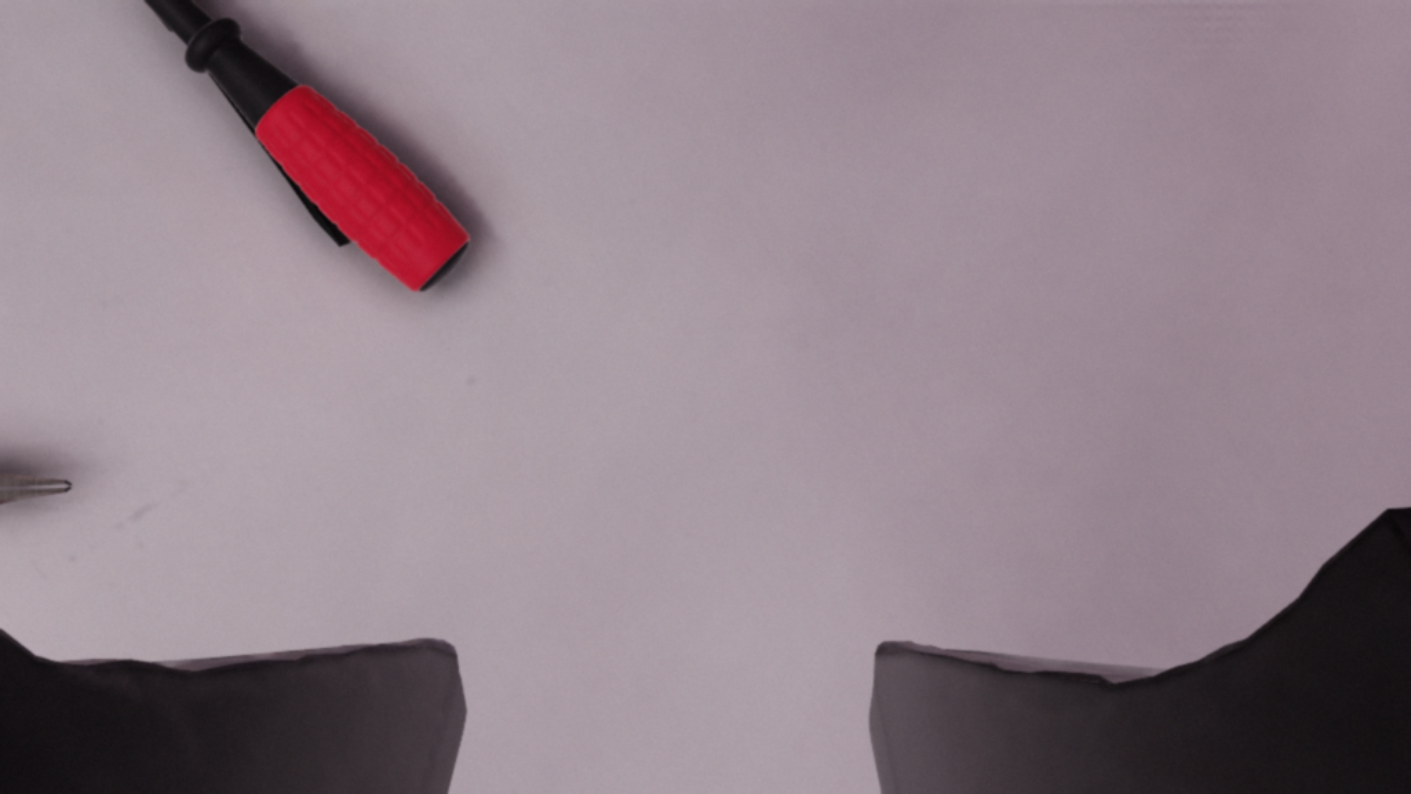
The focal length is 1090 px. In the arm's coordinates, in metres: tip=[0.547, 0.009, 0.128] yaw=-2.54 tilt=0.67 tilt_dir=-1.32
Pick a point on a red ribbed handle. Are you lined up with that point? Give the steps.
Red ribbed handle: pixel (356, 163)
Where the gripper would land if lowered straight down: (506, 551)
Error right in the picture: about -0.040 m
Error up in the picture: about 0.095 m
Picture right, in the arm's axes = (cos(yaw), sin(yaw)) = (cos(-2.54), sin(-2.54)) = (-0.824, -0.566)
Picture up, in the arm's axes = (-sin(yaw), cos(yaw)) = (0.566, -0.824)
Move = error right * picture right + error up * picture up = -0.040 * (-0.824, -0.566) + 0.095 * (0.566, -0.824) = (0.087, -0.056) m
Target = tip + move = (0.547, 0.009) + (0.087, -0.056) = (0.634, -0.047) m
Length of the move = sqrt(0.087^2 + (-0.056)^2) = 0.103 m
Lined up (within 0.02 m)? 0.103 >= 0.02, so no
